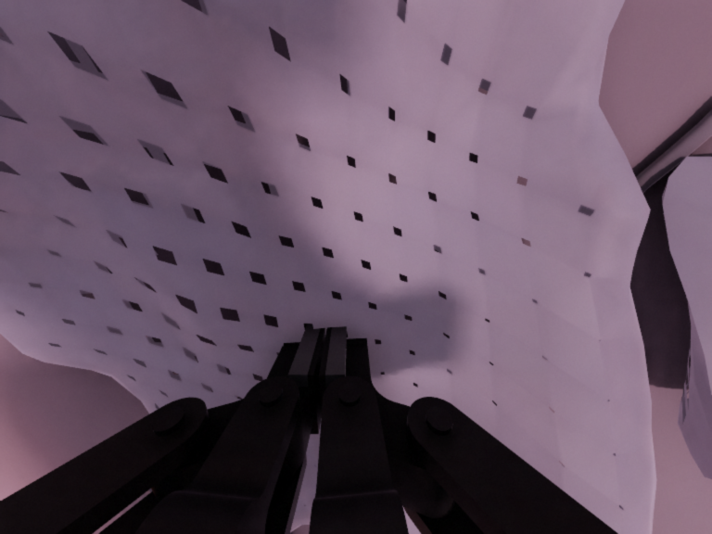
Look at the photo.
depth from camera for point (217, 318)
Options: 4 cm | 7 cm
7 cm
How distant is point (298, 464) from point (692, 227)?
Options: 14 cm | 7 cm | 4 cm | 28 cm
14 cm
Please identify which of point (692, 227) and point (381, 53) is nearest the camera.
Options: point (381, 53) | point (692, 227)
point (381, 53)
